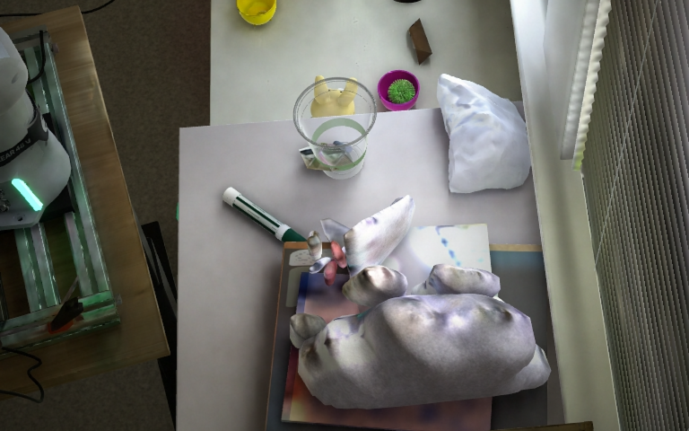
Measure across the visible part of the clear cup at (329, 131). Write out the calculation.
Actual size ≈ 10.4 cm
Edges: (320, 164), (344, 77)
Size in the image = sqrt((344 - 320)^2 + (164 - 77)^2) = 90 px
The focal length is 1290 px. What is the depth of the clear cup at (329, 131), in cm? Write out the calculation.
Distance from the camera = focal length * actual size / size in the image = 1290 * 10.4 / 90 = 149.1 cm
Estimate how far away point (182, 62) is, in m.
2.937
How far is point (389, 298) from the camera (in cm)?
127.2
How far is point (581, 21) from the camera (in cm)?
121.1
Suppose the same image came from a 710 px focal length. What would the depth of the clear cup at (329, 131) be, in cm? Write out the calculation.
Distance from the camera = focal length * actual size / size in the image = 710 * 10.4 / 90 = 82.0 cm
